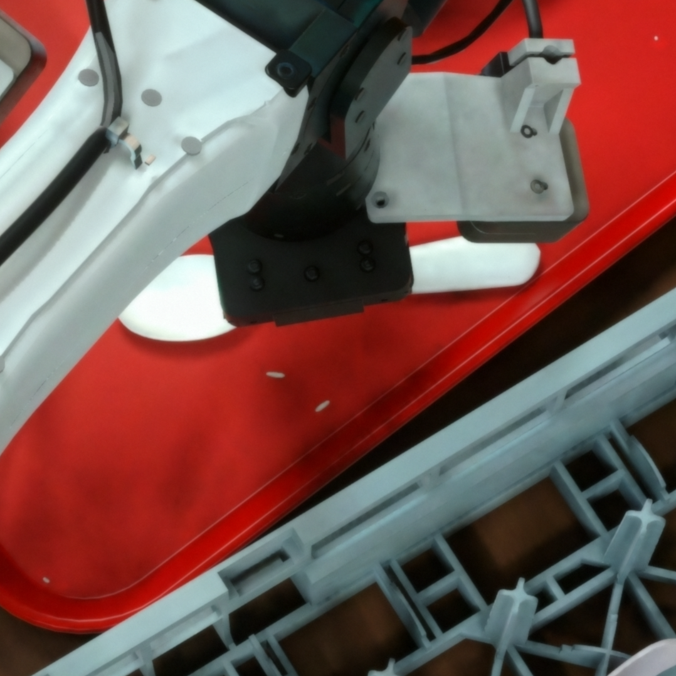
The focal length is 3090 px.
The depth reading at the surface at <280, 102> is 85.8 centimeters.
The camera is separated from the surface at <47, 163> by 82.7 centimeters.
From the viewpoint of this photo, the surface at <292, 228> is 103.7 centimeters away.
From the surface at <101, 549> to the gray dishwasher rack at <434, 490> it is 13.4 centimeters.
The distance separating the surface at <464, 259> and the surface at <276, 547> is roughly 15.9 centimeters.
